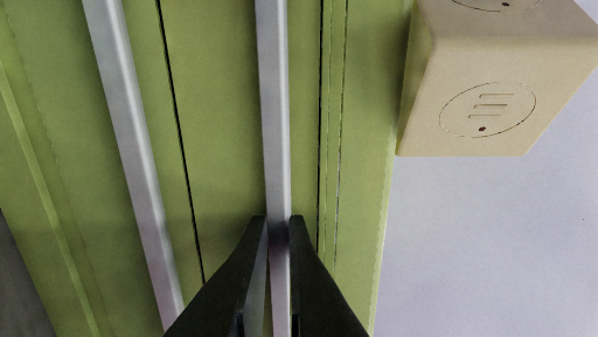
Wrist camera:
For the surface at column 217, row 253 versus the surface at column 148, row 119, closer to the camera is the surface at column 148, row 119.
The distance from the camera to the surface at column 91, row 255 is 17.1 cm.
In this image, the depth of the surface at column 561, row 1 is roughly 12.0 cm.
